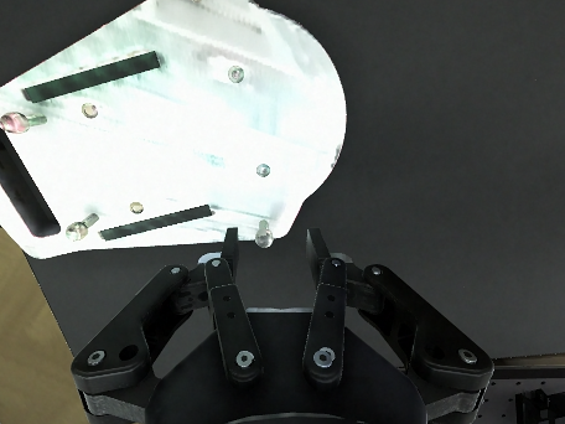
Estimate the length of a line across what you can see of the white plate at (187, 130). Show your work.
Actual size: about 27.7 cm
Edges: (8, 234), (323, 48)
Apparent size = sqrt((323 - 8)^2 + (234 - 48)^2) = 366 px
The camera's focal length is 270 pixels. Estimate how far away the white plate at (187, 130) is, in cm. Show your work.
Distance = focal length * actual size / apparent size = 270 * 27.7 / 366 = 20.4 cm
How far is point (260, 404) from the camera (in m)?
0.080
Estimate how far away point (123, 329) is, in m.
0.101
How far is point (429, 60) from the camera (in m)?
0.202
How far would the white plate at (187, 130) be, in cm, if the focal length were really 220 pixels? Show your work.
Distance = focal length * actual size / apparent size = 220 * 27.7 / 366 = 16.7 cm
